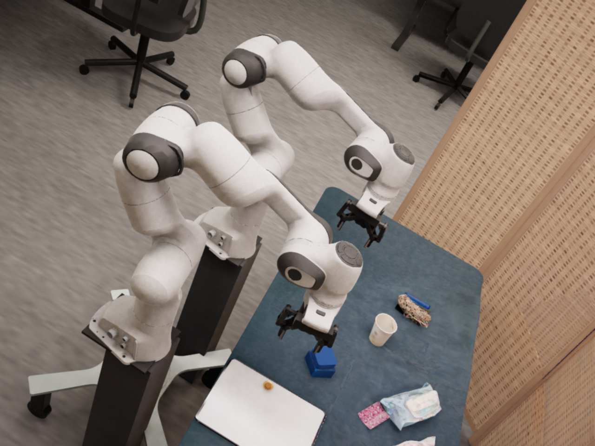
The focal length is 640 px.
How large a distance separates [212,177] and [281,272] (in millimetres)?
266

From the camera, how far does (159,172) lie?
48.89 inches

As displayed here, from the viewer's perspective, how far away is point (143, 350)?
1651 millimetres

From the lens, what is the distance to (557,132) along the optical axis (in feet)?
7.70

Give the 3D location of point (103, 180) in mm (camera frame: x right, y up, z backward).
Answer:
(-957, 210, -3143)

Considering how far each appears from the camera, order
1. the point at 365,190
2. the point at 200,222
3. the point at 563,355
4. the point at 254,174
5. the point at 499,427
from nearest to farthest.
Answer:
the point at 254,174
the point at 365,190
the point at 200,222
the point at 563,355
the point at 499,427

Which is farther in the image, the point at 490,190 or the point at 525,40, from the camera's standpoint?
the point at 490,190

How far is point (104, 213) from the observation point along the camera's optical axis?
299.5 centimetres

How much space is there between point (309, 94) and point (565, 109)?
1151mm

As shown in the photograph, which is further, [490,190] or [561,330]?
[490,190]

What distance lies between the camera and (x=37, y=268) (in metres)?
2.65

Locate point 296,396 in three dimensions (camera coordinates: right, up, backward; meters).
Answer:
(-0.002, -0.479, -1.766)

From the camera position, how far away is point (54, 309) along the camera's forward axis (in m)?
2.54

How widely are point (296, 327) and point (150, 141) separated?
0.53m

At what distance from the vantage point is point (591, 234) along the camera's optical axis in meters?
2.25

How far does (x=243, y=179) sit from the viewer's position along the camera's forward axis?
1.28m

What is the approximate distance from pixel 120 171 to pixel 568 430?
1626 millimetres
